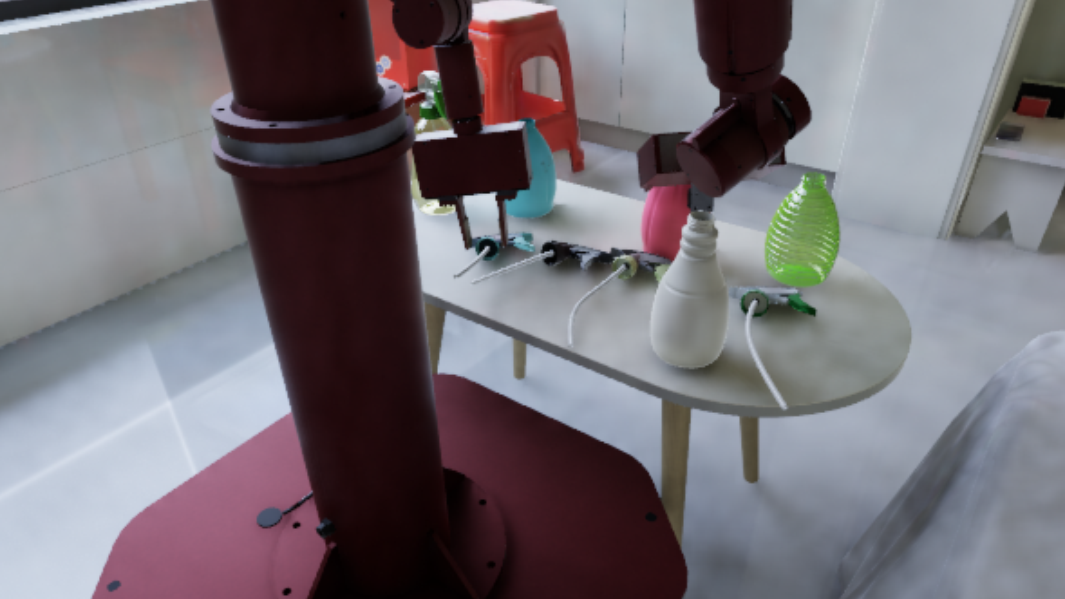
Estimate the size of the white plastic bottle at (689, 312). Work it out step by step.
True size ≈ 16.0 cm
Edges: (689, 213), (689, 367)
Size in pixels = 367 − 213 = 154 px
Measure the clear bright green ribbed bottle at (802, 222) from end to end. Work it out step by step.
True size ≈ 12.9 cm
Edges: (802, 180), (802, 287)
Size in pixels = 287 − 180 = 107 px
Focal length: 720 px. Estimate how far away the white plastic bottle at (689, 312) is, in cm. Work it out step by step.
Depth = focal length × true size / size in pixels = 720 × 16.0 / 154 = 74.8 cm
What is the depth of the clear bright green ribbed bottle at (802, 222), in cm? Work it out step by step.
Depth = focal length × true size / size in pixels = 720 × 12.9 / 107 = 86.8 cm
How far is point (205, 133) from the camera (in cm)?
176.8
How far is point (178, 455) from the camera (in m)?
1.261
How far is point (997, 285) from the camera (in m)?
1.648
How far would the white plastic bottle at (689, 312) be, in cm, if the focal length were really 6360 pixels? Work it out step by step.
Depth = focal length × true size / size in pixels = 6360 × 16.0 / 154 = 660.8 cm
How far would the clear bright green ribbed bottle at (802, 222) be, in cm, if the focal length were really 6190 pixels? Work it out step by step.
Depth = focal length × true size / size in pixels = 6190 × 12.9 / 107 = 746.3 cm
